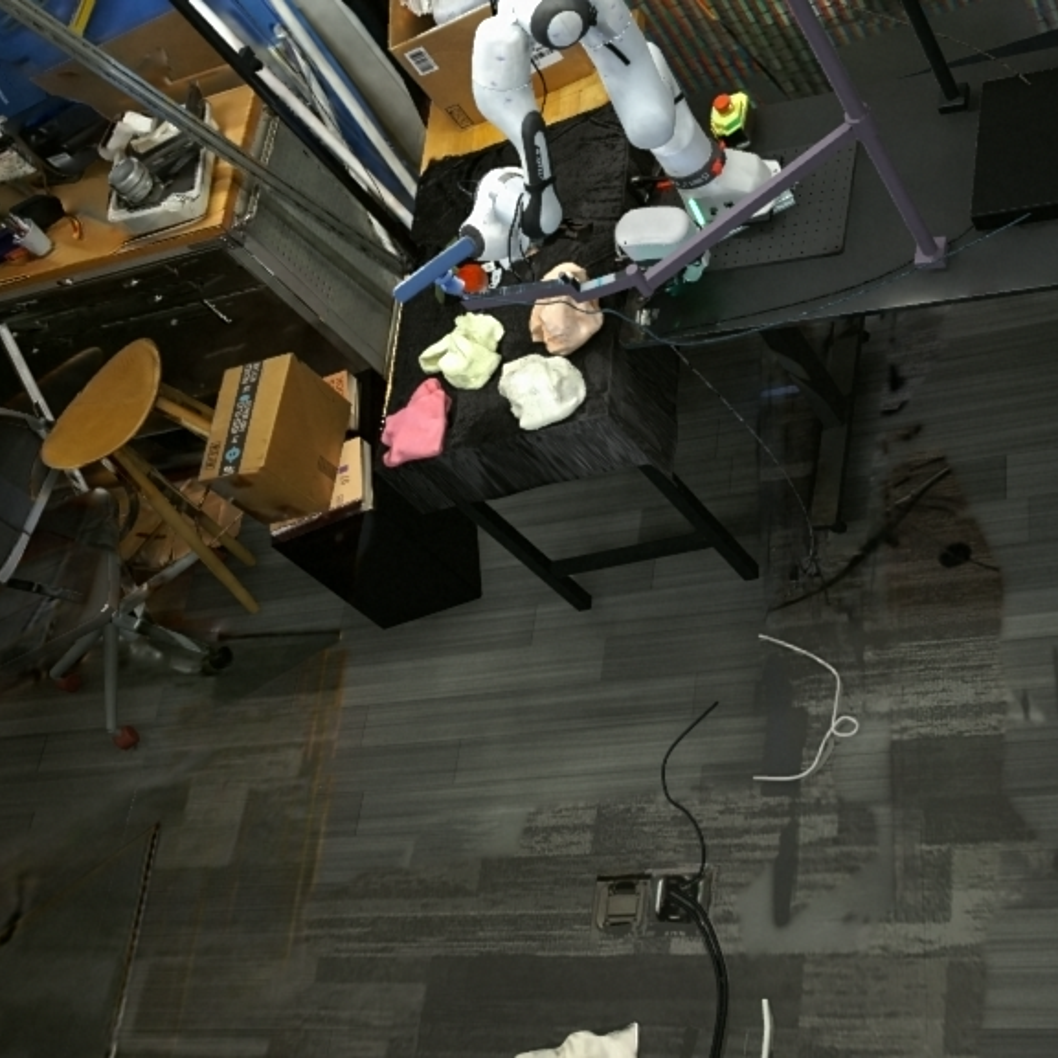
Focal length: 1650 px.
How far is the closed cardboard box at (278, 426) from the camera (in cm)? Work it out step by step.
Real size ≈ 43.9 cm
Opposite edges: (258, 521), (295, 354)
Size in the image = √((295 - 258)² + (521 - 354)²) = 171 px
Depth = focal length · real size / size in the image = 1650 · 43.9 / 171 = 423.6 cm
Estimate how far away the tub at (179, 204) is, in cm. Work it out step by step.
Real size ≈ 28.2 cm
Opposite edges: (110, 221), (210, 178)
Size in the image = √((210 - 110)² + (221 - 178)²) = 109 px
Depth = focal length · real size / size in the image = 1650 · 28.2 / 109 = 426.9 cm
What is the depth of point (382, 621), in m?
4.63
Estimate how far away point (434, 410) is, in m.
3.64
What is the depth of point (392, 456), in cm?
365.6
